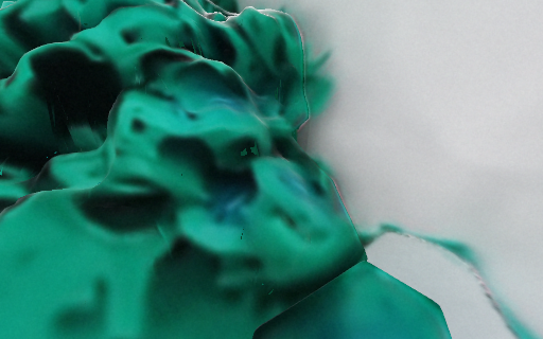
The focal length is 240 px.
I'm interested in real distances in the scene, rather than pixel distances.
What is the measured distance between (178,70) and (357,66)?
0.096 metres

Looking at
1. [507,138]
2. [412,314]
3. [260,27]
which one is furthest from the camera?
[260,27]

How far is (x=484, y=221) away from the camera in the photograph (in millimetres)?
99

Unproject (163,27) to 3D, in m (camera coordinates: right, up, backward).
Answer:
(-0.056, 0.074, -0.127)

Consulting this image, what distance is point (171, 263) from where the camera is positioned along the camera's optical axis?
0.090 metres

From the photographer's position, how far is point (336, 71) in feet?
0.488

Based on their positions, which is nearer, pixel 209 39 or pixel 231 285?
pixel 231 285

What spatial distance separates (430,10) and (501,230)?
0.298ft

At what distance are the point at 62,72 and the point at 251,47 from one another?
0.106m

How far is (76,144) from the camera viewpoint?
0.125m

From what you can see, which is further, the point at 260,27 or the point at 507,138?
the point at 260,27

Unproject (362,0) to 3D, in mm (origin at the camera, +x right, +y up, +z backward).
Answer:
(44, 83, -119)

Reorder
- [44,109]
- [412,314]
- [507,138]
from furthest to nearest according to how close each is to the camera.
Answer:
[44,109]
[507,138]
[412,314]

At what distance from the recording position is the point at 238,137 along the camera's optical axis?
0.117 m

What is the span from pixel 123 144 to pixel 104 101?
1.96 inches

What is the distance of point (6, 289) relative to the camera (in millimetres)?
70

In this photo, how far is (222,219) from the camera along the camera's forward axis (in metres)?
0.107

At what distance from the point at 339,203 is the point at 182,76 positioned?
0.107 meters

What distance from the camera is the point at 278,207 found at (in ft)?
0.326

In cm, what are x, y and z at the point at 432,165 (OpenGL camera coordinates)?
(7.6, 0.2, -11.6)

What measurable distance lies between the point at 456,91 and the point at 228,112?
101 millimetres

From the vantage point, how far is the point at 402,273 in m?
0.100
